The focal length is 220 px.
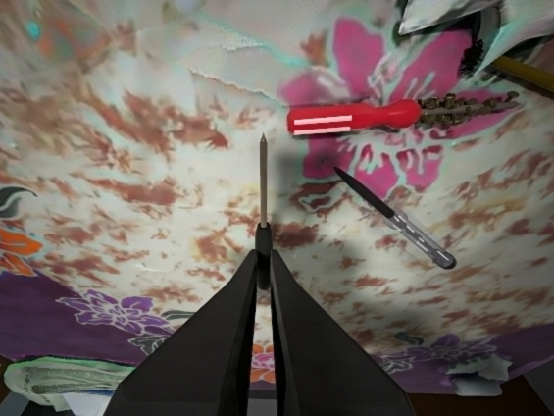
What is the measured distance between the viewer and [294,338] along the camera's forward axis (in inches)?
2.03

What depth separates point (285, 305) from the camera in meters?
0.064

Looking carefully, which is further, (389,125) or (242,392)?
(389,125)

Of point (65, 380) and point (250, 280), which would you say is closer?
point (250, 280)

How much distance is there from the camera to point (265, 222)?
0.323 feet

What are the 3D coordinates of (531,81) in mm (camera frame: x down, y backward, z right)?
(-57, -102, 112)

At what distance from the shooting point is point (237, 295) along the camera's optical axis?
6.8cm

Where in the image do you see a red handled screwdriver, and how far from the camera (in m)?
[324, 123], 0.102 m

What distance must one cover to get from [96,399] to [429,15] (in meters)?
0.568

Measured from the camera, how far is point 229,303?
0.208ft

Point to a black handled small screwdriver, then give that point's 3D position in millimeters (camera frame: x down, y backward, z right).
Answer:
(267, 240), at (14, -102, -5)

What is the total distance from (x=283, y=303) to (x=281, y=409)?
0.042 m

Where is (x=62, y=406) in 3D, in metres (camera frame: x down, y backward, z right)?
(0.351, -0.383, -0.386)

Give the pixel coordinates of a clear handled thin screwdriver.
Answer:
(428,244)

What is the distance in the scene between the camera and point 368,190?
133mm

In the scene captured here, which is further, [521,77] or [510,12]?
[521,77]

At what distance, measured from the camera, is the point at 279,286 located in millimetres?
75

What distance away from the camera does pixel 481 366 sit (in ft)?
1.048

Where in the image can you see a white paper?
(85, 405)

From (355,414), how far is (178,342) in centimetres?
3.6

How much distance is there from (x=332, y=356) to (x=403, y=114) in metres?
0.101
